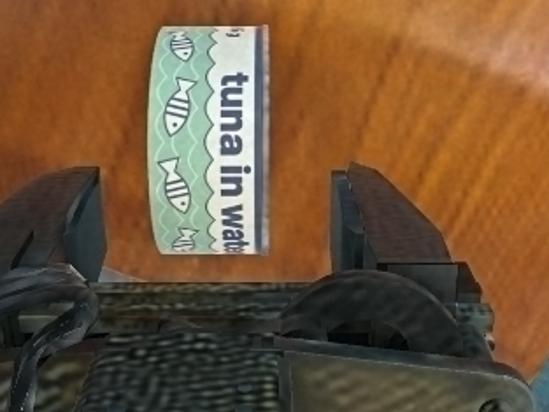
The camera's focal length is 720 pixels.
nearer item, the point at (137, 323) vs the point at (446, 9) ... the point at (137, 323)
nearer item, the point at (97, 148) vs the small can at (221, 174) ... the small can at (221, 174)
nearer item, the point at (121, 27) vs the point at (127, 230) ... the point at (121, 27)
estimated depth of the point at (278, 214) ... 0.254m
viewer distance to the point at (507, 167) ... 0.246m
